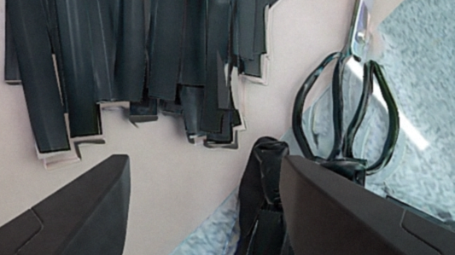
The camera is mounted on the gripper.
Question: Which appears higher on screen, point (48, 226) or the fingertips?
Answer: The fingertips are higher in the camera image.

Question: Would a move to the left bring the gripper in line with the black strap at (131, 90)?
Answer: yes

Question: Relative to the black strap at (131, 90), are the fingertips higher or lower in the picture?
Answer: The fingertips are lower in the picture.

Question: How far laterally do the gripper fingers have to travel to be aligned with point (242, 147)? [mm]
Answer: Just about 44 millimetres to the right.

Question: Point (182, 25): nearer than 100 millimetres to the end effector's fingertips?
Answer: no

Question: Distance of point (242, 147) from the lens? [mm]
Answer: Close to 342 millimetres.

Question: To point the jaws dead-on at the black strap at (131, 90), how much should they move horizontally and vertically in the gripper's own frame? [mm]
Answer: It's 40 millimetres to the left and 45 millimetres down.

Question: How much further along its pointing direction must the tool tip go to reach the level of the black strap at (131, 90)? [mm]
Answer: Approximately 199 millimetres.

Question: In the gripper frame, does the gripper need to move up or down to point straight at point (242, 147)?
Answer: In the gripper frame, pointing straight at point (242, 147) requires the gripper to move down.

